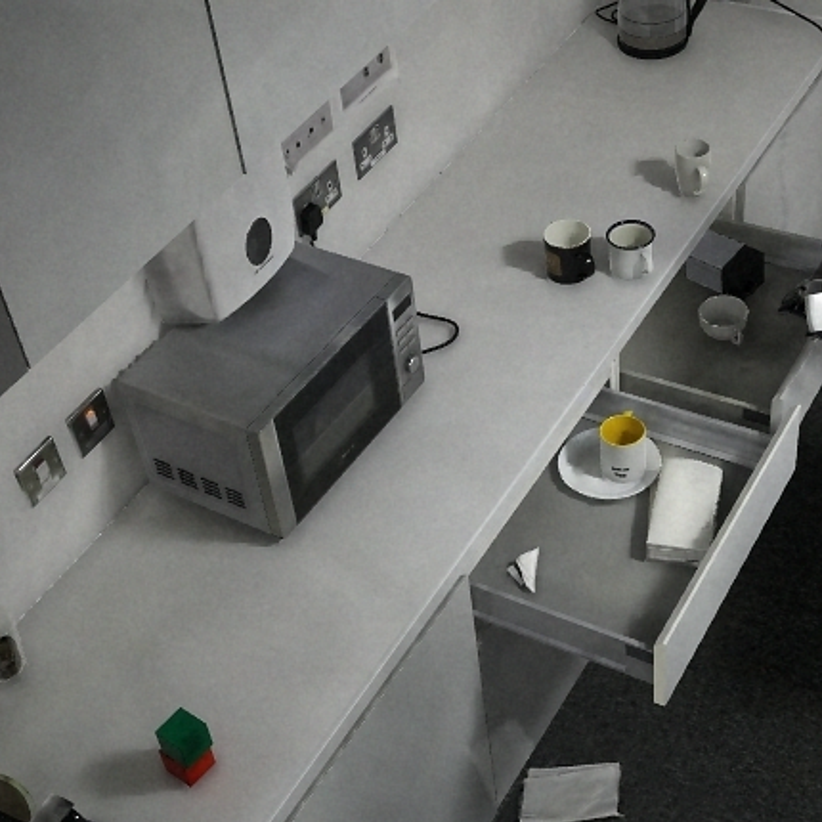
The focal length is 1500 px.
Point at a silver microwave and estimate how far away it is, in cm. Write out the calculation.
Location: (335, 366)
Edge pixels: (172, 493), (374, 265)
Apparent span = √((374 − 172)² + (493 − 265)²) = 305 px
Real span ≈ 51.1 cm
Distance = focal length × real span ÷ apparent span = 1500 × 51.1 ÷ 305 = 251.3 cm
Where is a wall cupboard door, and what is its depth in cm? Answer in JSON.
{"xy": [64, 88], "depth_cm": 172.7}
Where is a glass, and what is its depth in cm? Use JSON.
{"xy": [6, 658], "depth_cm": 224.3}
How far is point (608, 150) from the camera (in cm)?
317.8
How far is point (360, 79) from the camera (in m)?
2.797
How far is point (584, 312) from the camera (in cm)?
279.9
